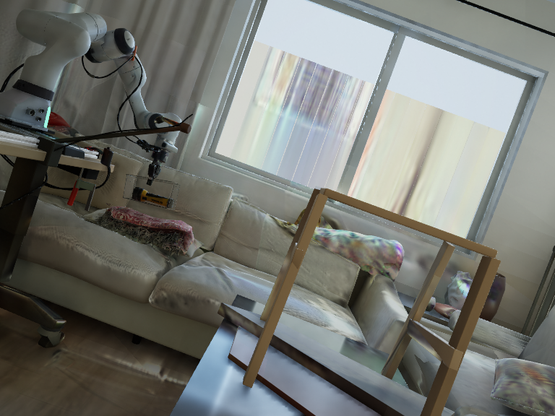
From where the picture was taken, the clear box seen at [165, 193] is about 223.5 centimetres away.
Of the red patterned folded blanket seen at [157, 228] and the spot at pixel [335, 347], the lower depth value goes to the spot at pixel [335, 347].
The picture puts the spot at pixel [230, 398] at a depth of 94.6 centimetres.
